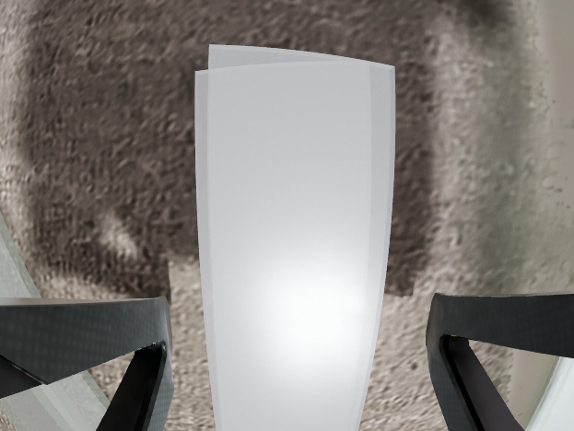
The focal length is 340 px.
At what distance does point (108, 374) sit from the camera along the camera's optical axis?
0.088 m

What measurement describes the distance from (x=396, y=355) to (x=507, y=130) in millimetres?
79

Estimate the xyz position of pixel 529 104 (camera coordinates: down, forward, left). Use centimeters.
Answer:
(-3.7, 8.7, -8.0)

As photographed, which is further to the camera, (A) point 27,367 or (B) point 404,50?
(B) point 404,50

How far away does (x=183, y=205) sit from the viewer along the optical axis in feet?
0.271

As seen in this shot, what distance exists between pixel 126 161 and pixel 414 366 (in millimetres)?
106

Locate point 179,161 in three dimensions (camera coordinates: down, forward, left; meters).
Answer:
(-0.014, 0.081, 0.027)

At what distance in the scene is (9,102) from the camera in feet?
0.238

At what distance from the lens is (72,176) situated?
78 mm

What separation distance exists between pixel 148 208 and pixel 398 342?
82 millimetres

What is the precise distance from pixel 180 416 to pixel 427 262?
3.62 inches

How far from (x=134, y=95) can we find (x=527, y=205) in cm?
12.3

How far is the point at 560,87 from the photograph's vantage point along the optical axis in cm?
8.7

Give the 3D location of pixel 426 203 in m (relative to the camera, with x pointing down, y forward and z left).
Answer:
(-0.004, 0.088, -0.039)

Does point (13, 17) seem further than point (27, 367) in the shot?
Yes

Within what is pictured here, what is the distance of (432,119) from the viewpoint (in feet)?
0.278

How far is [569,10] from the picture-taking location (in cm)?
8.3

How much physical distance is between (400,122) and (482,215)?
0.127 feet

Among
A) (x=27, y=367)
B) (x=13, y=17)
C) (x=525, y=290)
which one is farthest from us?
(x=525, y=290)

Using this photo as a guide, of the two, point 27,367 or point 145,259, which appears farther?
point 145,259

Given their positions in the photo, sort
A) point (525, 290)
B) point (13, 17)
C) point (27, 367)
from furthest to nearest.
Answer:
point (525, 290) > point (13, 17) > point (27, 367)

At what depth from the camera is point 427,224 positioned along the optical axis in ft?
0.293

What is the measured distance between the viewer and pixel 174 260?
8.5cm
